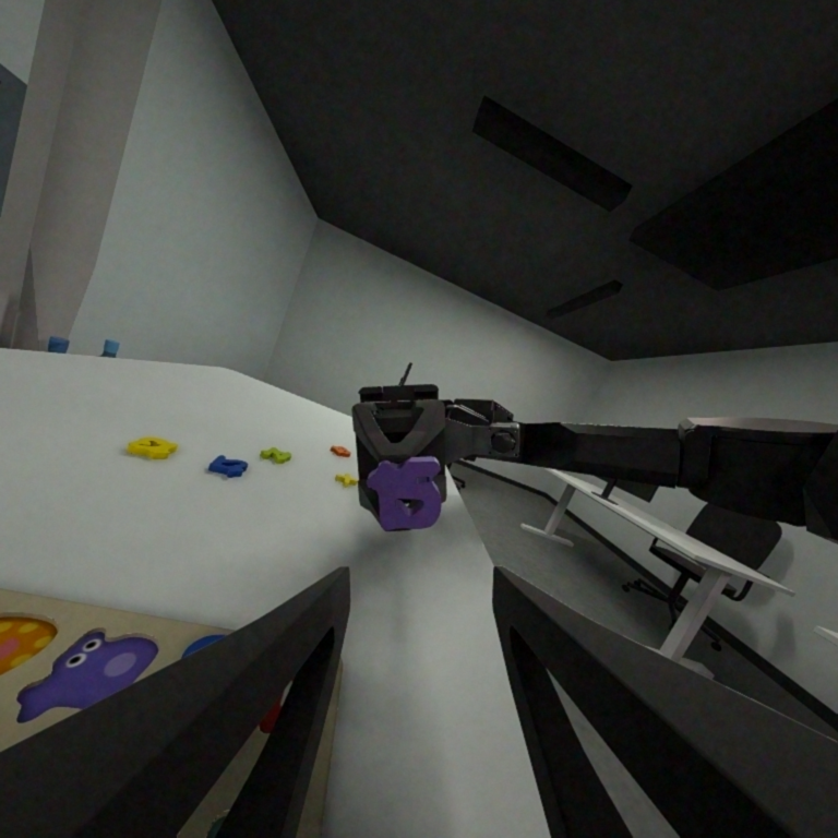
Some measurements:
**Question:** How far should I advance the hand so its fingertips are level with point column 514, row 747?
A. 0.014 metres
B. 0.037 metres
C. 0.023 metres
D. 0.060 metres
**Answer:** D.

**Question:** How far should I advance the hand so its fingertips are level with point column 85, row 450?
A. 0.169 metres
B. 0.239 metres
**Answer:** A.

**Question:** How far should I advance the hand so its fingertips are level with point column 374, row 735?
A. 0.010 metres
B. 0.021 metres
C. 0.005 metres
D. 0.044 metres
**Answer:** D.

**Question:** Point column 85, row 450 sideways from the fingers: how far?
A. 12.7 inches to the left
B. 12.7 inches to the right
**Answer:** A.

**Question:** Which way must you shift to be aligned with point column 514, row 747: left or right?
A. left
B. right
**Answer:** B.

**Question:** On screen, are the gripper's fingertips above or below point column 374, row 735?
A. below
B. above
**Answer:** B.

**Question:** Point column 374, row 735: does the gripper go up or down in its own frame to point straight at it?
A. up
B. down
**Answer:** B.

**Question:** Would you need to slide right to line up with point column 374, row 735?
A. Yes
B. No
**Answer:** B.

